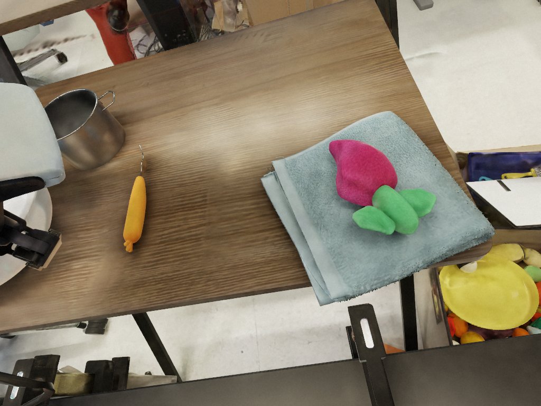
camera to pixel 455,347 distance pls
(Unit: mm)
That's 226 millimeters.
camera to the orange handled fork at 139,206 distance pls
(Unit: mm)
That's 374 millimeters.
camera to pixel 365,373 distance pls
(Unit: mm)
That's 212 millimeters.
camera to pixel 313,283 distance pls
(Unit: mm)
That's 285 millimeters.
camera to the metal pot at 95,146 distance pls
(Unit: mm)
That's 423 millimeters.
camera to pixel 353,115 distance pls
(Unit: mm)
That's 391 millimeters.
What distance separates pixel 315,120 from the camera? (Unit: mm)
Somewhere near 401 millimeters.
